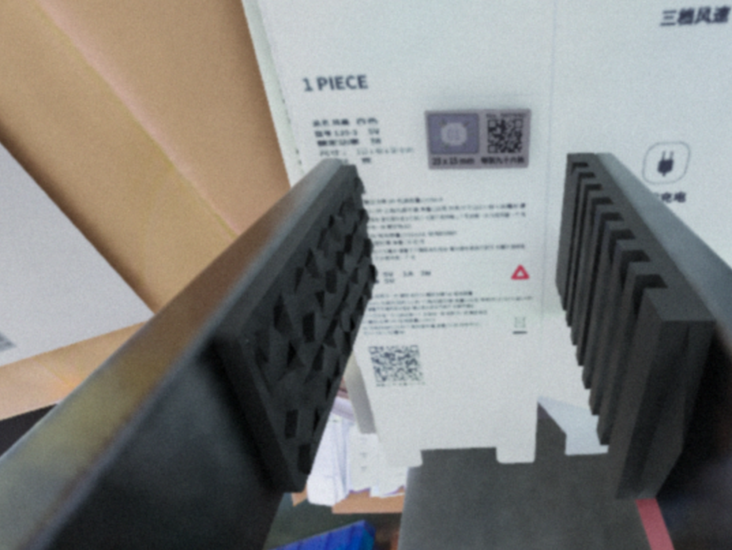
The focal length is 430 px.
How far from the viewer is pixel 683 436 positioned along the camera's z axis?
0.029 meters

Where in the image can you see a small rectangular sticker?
(509,150)

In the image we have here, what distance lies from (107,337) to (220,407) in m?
0.185

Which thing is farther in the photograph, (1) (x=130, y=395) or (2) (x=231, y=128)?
(2) (x=231, y=128)

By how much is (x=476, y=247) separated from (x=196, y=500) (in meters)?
0.095

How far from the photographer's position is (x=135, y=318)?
0.189 m

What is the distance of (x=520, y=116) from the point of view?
0.090 meters

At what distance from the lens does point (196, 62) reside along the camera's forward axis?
0.431 feet

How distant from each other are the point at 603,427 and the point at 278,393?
0.034 m

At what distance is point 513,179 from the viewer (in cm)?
10.1

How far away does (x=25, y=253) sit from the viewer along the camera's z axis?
0.181 metres

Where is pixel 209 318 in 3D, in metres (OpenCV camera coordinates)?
(-0.010, 0.003, 0.038)

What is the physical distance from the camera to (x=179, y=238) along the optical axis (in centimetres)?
16.9

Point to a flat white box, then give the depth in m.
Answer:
(267,60), 0.112 m

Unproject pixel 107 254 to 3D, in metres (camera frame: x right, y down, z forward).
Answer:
(-0.082, -0.010, 0.180)

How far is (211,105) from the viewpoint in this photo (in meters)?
0.138

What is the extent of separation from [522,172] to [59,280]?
167 millimetres
